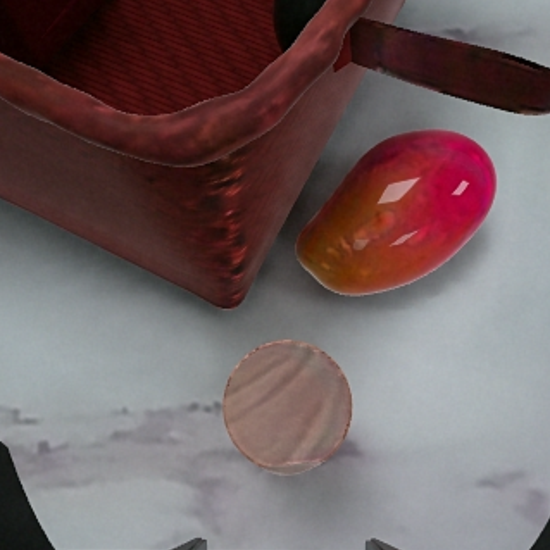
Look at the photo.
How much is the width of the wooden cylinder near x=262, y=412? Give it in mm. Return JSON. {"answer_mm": 43}
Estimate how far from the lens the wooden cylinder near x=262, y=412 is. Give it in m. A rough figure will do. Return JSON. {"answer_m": 0.20}
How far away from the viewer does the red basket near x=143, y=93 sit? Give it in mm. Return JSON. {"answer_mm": 360}
